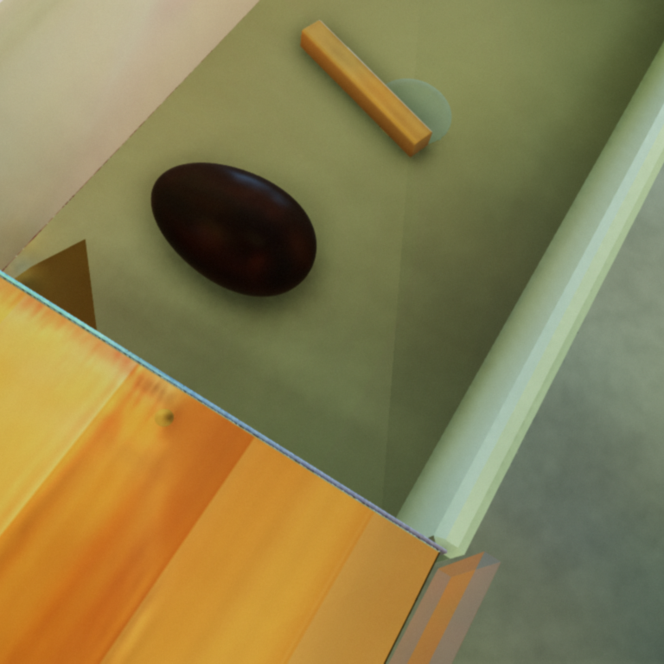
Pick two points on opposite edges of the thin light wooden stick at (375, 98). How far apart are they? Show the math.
Real size: about 7.1 cm
Edge pixels: (305, 28), (424, 147)
Apparent size = sqrt((424 - 305)^2 + (147 - 28)^2) = 168 px
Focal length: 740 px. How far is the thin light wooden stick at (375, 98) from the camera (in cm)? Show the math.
Distance from the camera = focal length * real size / apparent size = 740 * 7.1 / 168 = 31.3 cm
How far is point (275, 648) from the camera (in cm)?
14.8
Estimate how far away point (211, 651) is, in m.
0.14
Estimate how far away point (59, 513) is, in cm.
14.9
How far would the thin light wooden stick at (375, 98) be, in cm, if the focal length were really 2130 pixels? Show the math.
Distance from the camera = focal length * real size / apparent size = 2130 * 7.1 / 168 = 90.0 cm
